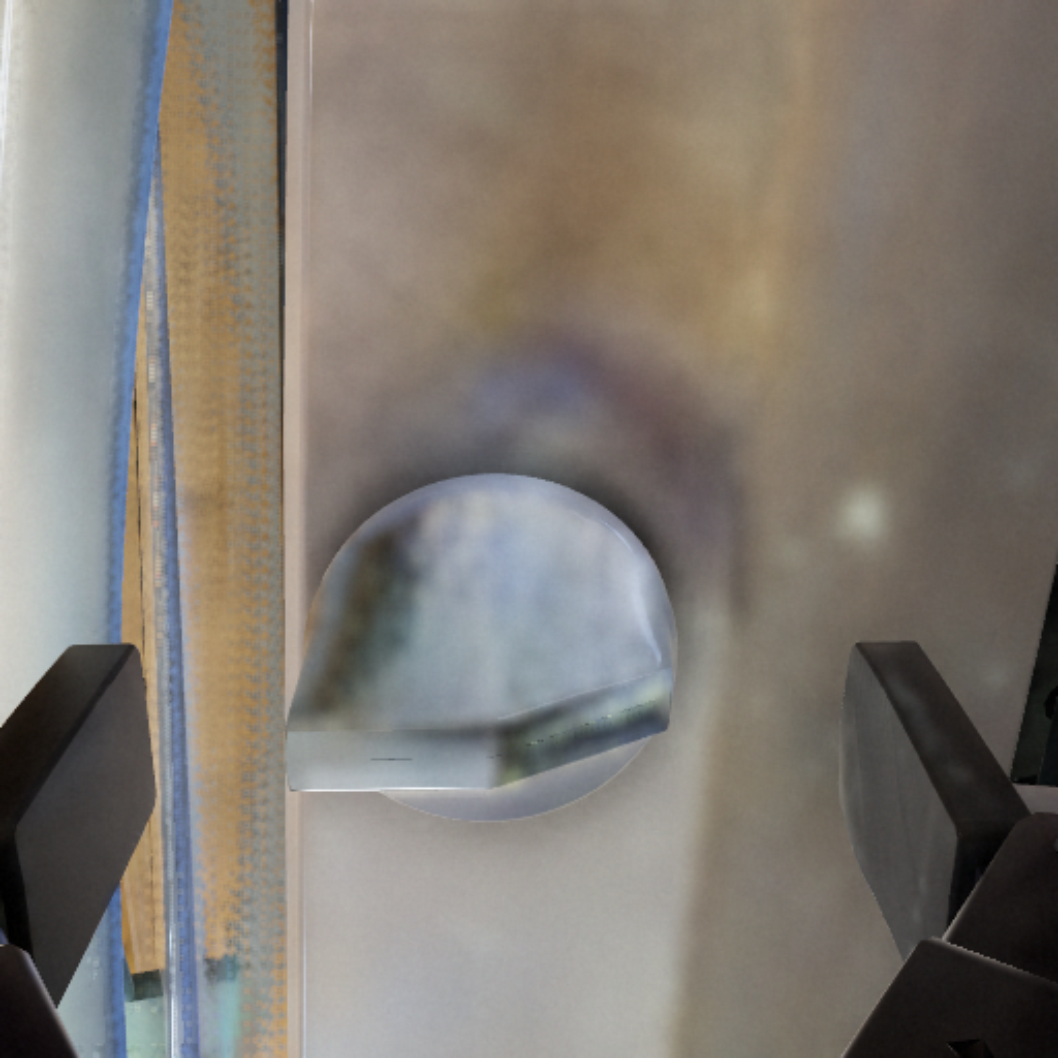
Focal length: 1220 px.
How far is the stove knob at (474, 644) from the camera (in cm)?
14.7
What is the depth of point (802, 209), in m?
0.144
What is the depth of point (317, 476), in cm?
15.5
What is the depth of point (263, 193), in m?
0.247
